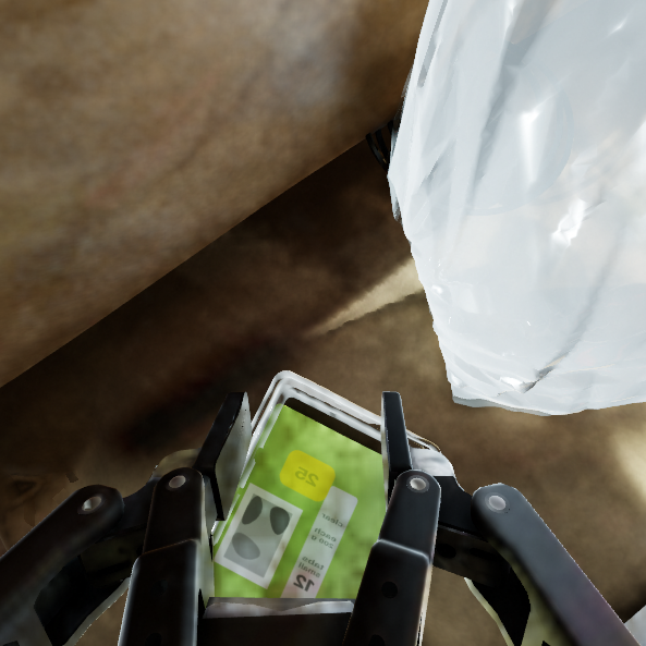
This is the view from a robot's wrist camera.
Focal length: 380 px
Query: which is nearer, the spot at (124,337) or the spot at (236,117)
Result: The spot at (236,117)
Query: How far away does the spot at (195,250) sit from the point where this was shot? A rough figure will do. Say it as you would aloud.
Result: Eighteen centimetres
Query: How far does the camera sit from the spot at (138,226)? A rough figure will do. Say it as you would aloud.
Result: Fourteen centimetres
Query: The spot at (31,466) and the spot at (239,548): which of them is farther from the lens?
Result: The spot at (31,466)
